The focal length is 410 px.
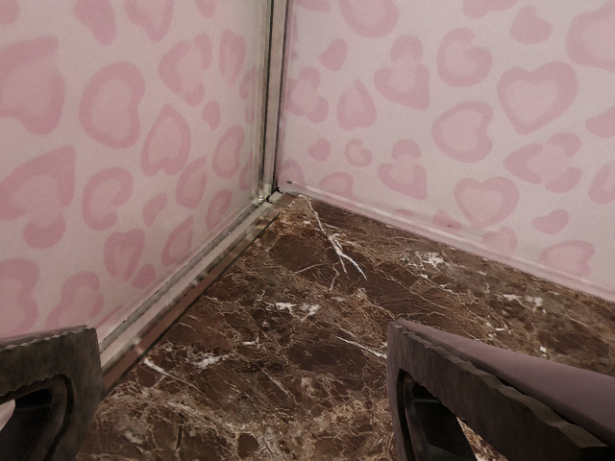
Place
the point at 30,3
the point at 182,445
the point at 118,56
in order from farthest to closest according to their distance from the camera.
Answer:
the point at 118,56
the point at 182,445
the point at 30,3

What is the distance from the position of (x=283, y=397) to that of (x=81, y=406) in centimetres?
27.8

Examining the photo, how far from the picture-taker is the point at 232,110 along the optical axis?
50.1 centimetres

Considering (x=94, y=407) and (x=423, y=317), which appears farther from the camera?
(x=423, y=317)

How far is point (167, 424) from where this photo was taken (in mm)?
306

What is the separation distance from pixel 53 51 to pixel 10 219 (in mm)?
121

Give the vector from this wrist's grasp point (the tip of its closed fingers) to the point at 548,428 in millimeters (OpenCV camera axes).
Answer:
(29, -11, -53)

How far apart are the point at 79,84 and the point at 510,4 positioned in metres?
0.392

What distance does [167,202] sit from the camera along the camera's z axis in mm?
451

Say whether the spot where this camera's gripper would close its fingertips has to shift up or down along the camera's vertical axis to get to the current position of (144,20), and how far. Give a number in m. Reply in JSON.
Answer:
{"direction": "up", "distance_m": 0.198}

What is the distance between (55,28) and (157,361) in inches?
10.15

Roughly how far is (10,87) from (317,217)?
1.126 ft

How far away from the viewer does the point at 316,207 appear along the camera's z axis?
0.547 metres

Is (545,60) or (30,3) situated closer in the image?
(30,3)

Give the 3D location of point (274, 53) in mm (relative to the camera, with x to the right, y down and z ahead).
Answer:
(-39, -209, 488)

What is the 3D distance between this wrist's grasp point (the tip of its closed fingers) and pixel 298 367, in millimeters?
288

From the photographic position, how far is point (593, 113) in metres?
0.416

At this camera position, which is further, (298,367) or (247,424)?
(298,367)

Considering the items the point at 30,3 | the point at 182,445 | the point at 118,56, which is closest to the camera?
the point at 30,3

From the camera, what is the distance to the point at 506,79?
432 mm

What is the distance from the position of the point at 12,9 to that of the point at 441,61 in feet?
1.254

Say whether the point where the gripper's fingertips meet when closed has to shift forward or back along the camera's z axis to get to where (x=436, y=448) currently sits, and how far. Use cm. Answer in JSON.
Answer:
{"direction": "back", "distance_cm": 1.8}

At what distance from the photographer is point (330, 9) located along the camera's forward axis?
0.467 metres

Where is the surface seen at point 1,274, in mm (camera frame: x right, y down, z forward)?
(-223, 32, 302)

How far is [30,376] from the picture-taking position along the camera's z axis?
0.199 ft

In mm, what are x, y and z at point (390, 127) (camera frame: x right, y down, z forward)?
(102, -127, 509)

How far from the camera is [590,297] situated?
0.467 meters
